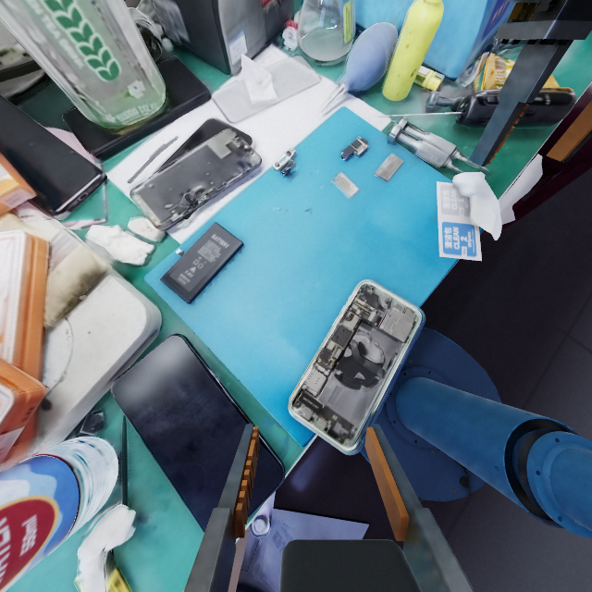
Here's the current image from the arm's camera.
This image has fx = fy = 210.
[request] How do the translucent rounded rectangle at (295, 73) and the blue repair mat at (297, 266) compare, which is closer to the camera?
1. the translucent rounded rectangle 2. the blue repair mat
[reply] 2
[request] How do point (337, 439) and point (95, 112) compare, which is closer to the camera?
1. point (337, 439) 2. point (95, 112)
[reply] 1
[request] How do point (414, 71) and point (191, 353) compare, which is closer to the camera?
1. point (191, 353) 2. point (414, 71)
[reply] 1
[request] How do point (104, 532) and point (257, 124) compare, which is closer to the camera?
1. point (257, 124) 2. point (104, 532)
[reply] 2
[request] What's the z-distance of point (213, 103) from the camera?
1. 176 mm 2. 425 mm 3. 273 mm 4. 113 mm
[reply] 3
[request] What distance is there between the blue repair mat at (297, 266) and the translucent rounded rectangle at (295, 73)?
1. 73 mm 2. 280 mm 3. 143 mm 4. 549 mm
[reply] 2
